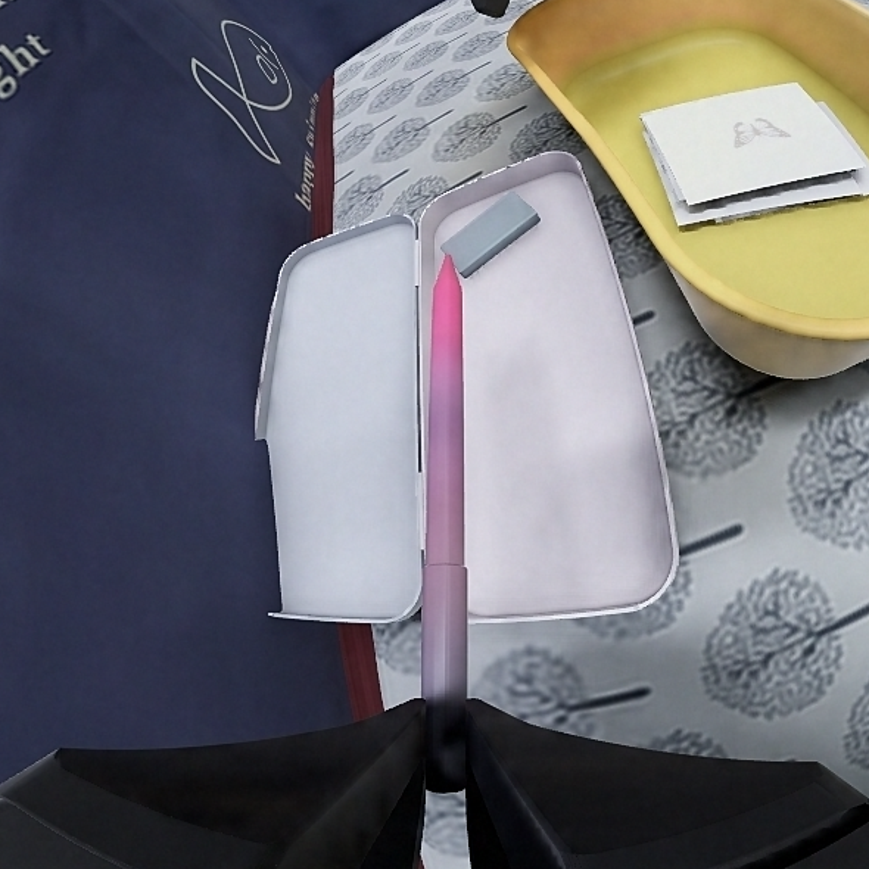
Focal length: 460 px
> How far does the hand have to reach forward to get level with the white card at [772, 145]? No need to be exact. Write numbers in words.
Four centimetres.
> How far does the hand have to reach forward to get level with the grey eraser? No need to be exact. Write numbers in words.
Twelve centimetres.
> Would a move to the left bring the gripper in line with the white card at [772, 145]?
No.
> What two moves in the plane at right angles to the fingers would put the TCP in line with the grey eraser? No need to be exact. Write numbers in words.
Right: one centimetre, then up: seventeen centimetres.
